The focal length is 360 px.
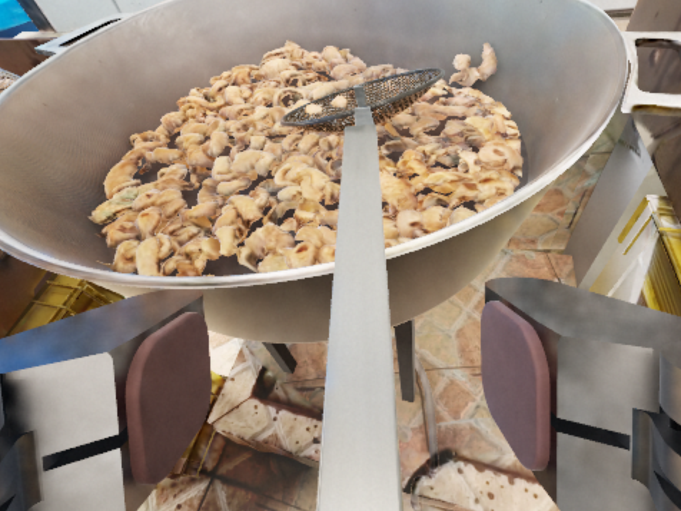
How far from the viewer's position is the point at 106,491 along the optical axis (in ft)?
0.232

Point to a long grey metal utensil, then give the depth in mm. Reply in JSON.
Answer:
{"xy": [359, 322], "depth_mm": 128}

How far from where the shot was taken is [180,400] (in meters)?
0.087

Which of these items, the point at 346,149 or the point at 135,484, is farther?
the point at 346,149

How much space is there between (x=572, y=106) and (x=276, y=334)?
34.3 centimetres

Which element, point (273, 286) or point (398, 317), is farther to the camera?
point (398, 317)

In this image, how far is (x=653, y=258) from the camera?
409mm

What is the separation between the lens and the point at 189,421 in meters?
0.091

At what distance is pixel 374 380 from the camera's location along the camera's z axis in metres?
0.113

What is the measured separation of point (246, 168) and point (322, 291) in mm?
242

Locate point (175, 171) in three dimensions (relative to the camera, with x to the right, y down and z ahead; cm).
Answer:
(-19.0, -10.1, 42.2)

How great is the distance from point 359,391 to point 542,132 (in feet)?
1.298

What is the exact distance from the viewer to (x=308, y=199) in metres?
0.352

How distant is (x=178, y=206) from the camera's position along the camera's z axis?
1.275 ft

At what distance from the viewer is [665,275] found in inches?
15.10

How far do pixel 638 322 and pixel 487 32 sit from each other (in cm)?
54.1

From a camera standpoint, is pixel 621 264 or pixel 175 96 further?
pixel 175 96

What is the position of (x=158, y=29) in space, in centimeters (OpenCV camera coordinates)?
(-26.5, -33.4, 51.4)
